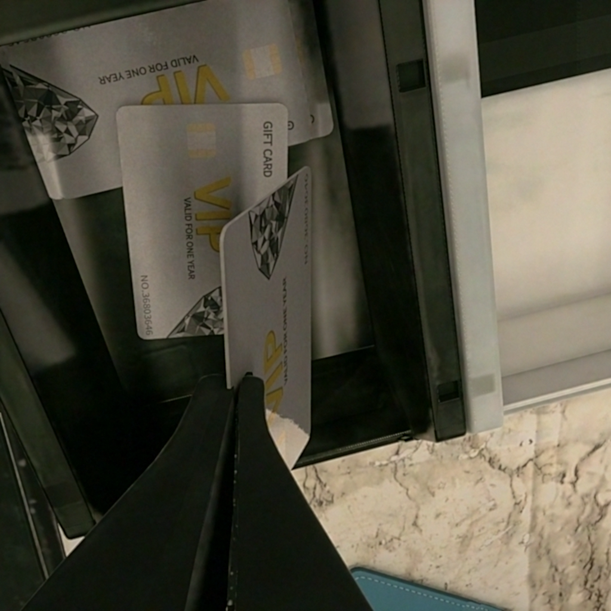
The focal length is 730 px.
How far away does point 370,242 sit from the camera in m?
0.24

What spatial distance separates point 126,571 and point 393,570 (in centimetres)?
26.5

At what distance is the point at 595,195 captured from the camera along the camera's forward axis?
275 millimetres

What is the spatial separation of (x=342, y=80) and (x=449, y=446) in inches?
6.86

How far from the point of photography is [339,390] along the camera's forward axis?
0.28 metres

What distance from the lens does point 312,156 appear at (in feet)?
0.82

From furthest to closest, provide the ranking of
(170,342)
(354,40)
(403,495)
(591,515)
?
(591,515)
(403,495)
(170,342)
(354,40)

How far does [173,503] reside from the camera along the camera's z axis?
0.13 m

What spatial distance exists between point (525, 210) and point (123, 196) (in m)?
0.14

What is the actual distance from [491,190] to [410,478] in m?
0.14

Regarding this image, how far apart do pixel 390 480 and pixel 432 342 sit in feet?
0.47

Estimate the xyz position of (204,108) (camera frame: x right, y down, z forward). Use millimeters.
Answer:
(-32, -62, 231)

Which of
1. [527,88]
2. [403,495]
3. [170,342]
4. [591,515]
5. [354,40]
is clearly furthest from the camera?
[591,515]

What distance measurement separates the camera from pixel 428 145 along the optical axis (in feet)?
0.57

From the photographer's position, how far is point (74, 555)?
0.12 meters

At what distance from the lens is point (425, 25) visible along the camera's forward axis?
16.2cm

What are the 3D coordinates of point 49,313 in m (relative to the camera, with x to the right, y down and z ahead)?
(-0.074, 0.002, 0.212)

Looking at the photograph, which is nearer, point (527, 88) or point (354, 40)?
point (354, 40)

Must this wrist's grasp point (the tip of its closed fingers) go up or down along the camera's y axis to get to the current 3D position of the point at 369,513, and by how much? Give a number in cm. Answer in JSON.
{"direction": "down", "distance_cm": 6.6}

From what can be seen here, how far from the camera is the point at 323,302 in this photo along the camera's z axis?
277 millimetres

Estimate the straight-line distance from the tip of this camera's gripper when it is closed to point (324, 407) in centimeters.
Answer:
10.7

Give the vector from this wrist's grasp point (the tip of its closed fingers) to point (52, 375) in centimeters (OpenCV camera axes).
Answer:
(-5.4, -1.0, 2.9)

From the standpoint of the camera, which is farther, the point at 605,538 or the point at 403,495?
the point at 605,538

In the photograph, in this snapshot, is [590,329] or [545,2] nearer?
[545,2]

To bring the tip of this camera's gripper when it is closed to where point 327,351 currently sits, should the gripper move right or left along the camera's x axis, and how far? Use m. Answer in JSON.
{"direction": "right", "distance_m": 0.024}

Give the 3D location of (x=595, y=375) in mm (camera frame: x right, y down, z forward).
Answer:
(104, 25, 263)

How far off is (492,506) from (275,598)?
0.854ft
